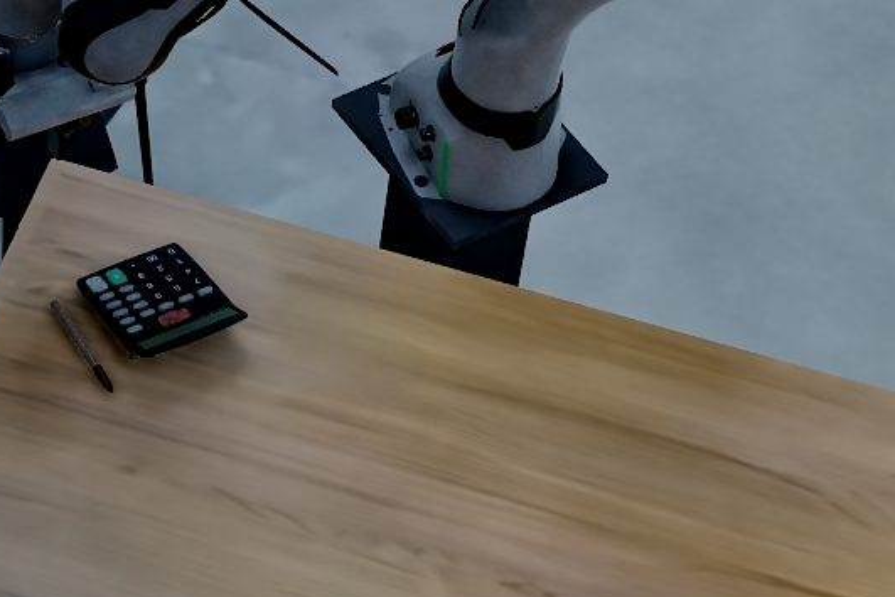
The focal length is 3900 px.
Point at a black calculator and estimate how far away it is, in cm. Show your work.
Position in the image: (140, 319)
Edge pixels: (102, 323), (212, 279)
Apparent span = sqrt((212 - 102)**2 + (323 - 279)**2) = 118 px
True span ~ 12.3 cm
Depth = focal length * true span / apparent span = 3900 * 12.3 / 118 = 406.5 cm
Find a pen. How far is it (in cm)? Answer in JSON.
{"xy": [58, 309], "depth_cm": 388.6}
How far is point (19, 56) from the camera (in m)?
3.651
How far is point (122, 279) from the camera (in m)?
3.904
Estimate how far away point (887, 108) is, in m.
5.219
